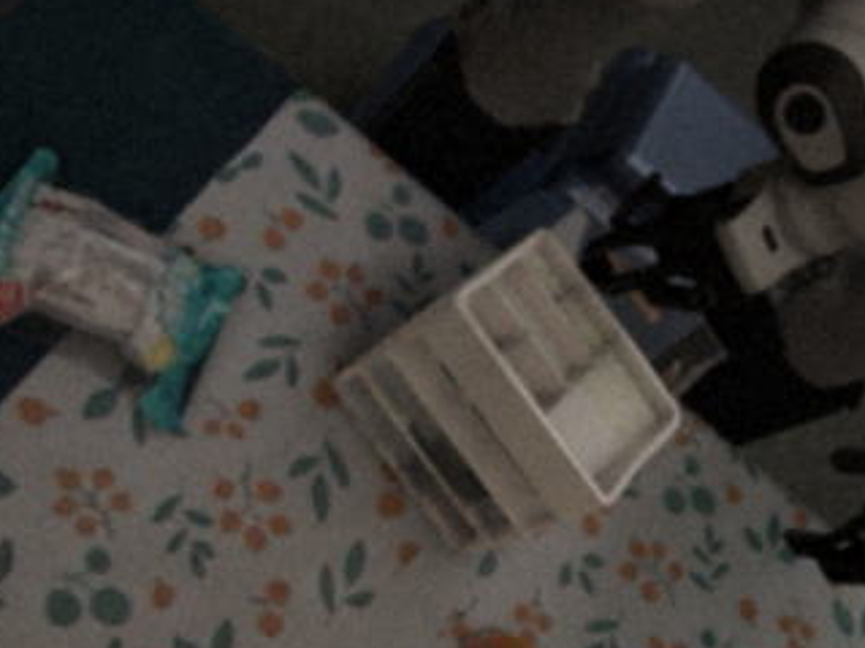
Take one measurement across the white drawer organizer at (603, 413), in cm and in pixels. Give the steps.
Physical size ~ 21.9 cm
Edges: (464, 279), (618, 493)
Size in the image = sqrt((618 - 464)**2 + (493 - 279)**2) = 264 px
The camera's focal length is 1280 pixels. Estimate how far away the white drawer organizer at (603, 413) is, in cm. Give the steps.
Depth = focal length * physical size / size in the image = 1280 * 21.9 / 264 = 106.2 cm
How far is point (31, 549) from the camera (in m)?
1.05
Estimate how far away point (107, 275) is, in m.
1.12
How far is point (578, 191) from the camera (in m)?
1.51
